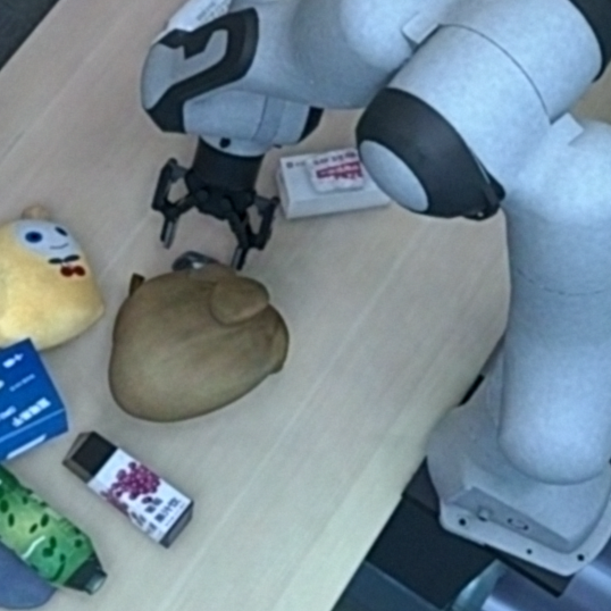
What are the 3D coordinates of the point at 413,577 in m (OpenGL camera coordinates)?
(0.141, -0.355, -1.812)

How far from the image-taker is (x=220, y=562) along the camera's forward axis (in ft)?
4.944

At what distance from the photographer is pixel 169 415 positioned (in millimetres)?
1441

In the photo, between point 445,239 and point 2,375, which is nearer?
point 2,375

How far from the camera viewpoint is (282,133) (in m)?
1.376

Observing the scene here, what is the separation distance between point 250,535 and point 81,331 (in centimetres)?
29.8

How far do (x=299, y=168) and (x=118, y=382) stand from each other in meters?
0.377

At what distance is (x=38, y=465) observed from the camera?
1.525m

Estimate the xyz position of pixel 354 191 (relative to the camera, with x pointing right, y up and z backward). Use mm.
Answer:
(57, 134, -1665)

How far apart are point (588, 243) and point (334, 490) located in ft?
1.986

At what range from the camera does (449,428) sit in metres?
1.526

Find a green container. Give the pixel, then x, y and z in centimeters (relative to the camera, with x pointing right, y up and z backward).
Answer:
[55, 558], at (-26.1, -26.4, -142.2)

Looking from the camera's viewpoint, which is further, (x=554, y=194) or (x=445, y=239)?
(x=445, y=239)

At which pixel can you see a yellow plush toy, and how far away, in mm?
(10, 271), 1545 mm

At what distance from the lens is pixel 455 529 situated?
153.4 centimetres

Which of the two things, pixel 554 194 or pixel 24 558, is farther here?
pixel 24 558

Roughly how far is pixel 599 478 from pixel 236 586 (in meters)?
0.404

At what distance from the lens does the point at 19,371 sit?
1473 mm

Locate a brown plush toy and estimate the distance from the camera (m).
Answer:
(210,324), 1.442 m

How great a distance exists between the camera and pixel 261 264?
1.662 meters

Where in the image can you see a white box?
[290,186]
